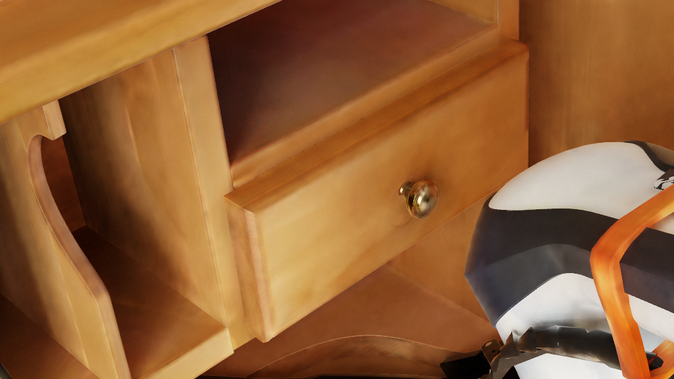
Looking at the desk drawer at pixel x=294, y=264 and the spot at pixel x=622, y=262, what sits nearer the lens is the spot at pixel x=622, y=262.
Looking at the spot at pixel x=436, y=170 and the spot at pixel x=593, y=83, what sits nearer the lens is the spot at pixel x=436, y=170.
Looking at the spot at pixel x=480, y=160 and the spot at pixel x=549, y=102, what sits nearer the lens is the spot at pixel x=480, y=160.
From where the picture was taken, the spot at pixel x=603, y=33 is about 0.70m away.
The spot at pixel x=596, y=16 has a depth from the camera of 0.70m.
